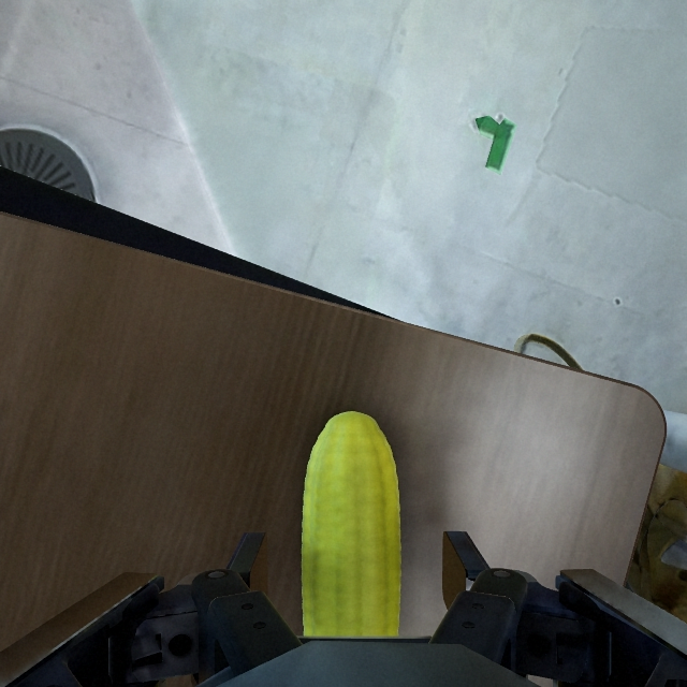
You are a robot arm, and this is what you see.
**Tell me how far into the scene the yellow corn seen at column 352, row 525 sits, measured from the camera. [cm] Round it.**
19 centimeters

**Camera-to-spot at column 508, row 502 range? [cm] Round it.**
22 centimeters

**Checking: how far is the spot at column 466, row 453 from my camera right now? [cm] Round it.**
22 centimeters

